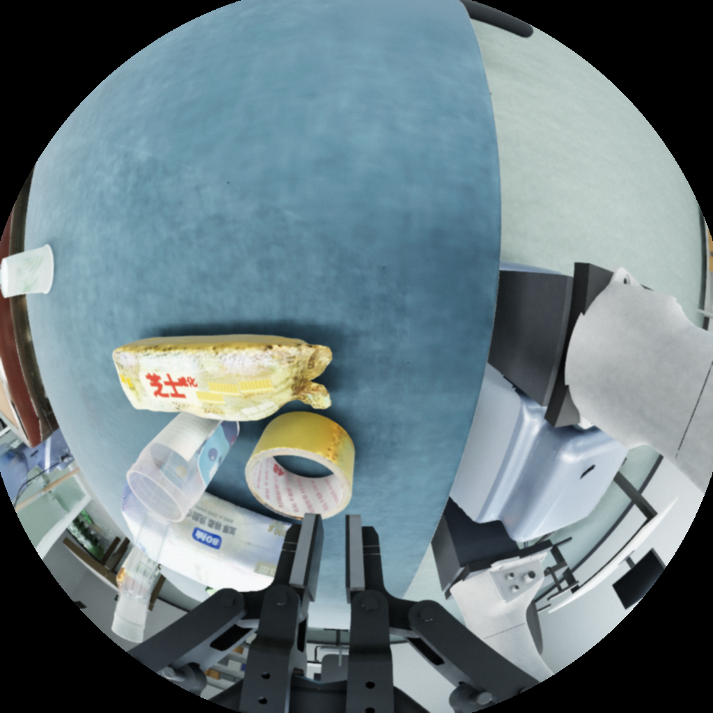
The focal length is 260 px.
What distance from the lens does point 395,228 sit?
0.570ft

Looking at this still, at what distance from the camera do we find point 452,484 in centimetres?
25.5

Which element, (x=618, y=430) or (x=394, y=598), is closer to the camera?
(x=394, y=598)

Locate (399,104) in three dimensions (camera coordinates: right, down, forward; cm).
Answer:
(3.5, -20.6, 13.6)

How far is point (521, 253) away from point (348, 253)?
101.7 cm

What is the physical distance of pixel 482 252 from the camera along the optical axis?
0.178m

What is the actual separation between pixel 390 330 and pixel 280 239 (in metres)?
0.110

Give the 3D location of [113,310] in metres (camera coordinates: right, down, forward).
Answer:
(-0.264, -0.049, 0.189)

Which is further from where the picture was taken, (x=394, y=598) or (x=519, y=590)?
(x=519, y=590)

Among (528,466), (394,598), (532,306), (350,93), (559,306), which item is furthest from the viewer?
(528,466)

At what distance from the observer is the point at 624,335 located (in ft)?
0.425

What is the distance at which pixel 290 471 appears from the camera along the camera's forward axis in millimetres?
246

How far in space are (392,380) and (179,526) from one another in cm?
27.3

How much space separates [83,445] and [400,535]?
56.4cm

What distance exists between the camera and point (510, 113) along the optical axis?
630 mm

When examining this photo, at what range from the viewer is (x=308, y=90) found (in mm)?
131

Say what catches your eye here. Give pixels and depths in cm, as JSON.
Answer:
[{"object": "yellow snack pack", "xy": [239, 380], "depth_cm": 15.5}, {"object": "clear tube", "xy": [149, 553], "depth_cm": 8.9}]

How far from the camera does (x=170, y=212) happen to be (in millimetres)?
162
